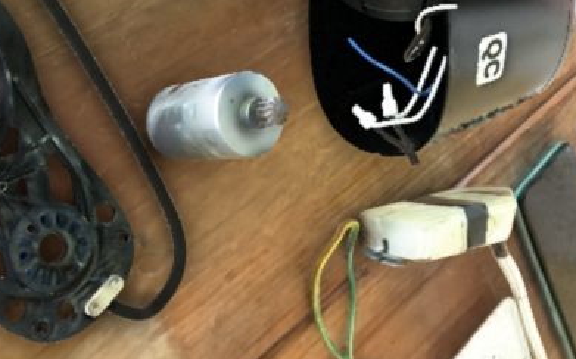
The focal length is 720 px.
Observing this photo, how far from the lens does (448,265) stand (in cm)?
49.0

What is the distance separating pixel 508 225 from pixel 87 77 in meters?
0.267

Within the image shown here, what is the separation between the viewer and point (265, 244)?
0.387 m

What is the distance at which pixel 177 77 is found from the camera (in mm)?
351

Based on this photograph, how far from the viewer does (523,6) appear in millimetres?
373

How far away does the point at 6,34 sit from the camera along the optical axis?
11.53 inches

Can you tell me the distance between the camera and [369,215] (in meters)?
0.423

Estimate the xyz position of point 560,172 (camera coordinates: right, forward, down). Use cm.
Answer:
(19.9, 55.5, -0.3)

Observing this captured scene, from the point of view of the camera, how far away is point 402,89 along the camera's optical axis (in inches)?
17.70

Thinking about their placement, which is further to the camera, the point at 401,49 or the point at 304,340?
the point at 401,49

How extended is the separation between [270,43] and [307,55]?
2.6 cm

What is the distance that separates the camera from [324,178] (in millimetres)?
416

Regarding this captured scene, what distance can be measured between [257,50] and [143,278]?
0.134 meters

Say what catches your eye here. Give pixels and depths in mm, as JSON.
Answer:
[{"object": "silver electric motor", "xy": [215, 130], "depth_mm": 293}, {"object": "black appliance housing", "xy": [370, 27], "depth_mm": 433}, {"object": "cream taped box", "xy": [452, 209], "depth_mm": 416}]

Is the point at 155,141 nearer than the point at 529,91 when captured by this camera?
Yes

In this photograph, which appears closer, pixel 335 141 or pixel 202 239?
pixel 202 239

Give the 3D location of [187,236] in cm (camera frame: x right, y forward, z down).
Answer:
(-5.0, 35.4, 2.8)

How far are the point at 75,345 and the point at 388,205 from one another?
0.206 metres
